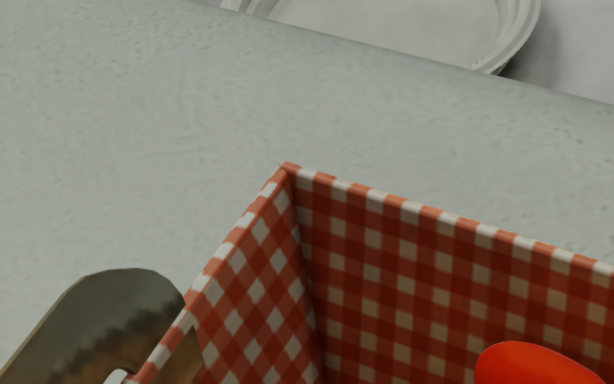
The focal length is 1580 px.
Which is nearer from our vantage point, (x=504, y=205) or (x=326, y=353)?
(x=326, y=353)

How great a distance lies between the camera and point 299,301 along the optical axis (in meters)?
0.41

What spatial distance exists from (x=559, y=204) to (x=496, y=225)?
2.3 centimetres

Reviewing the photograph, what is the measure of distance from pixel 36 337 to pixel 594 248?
0.23 meters

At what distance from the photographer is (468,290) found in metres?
0.39

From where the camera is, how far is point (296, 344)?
16.06 inches

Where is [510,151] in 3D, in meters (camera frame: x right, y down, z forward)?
(0.072, -0.014, 0.556)

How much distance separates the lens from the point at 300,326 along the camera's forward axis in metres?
0.41

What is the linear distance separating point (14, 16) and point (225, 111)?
0.393 ft

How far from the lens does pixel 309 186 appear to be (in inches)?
15.66

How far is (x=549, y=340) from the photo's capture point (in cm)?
37.8

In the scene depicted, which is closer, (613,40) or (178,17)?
(178,17)

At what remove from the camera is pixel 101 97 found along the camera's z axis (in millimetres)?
608

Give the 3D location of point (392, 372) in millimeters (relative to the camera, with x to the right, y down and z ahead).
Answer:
(22, 47, 408)

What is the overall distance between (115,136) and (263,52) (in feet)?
0.23

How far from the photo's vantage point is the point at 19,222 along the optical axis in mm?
559

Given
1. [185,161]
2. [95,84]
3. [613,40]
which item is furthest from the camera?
[613,40]

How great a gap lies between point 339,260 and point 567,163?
0.17 m

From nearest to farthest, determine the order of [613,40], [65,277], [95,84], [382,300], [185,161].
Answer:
[382,300] < [65,277] < [185,161] < [95,84] < [613,40]

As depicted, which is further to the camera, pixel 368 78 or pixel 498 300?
pixel 368 78

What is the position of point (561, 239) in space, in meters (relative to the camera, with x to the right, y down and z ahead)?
(0.084, 0.016, 0.520)

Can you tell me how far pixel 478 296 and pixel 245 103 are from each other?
0.23 m

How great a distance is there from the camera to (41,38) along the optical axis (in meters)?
0.64
